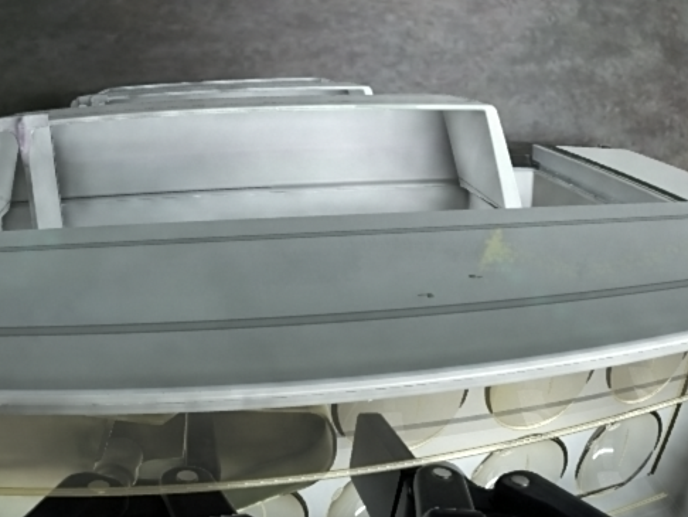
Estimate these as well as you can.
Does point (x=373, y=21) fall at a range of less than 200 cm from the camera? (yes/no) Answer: Yes
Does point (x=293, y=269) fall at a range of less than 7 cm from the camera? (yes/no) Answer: No
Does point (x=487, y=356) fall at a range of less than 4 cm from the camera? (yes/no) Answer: No
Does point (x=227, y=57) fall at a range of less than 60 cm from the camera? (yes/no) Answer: No
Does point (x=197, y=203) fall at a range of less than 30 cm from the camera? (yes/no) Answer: No
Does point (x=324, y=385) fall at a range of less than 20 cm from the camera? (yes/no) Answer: Yes
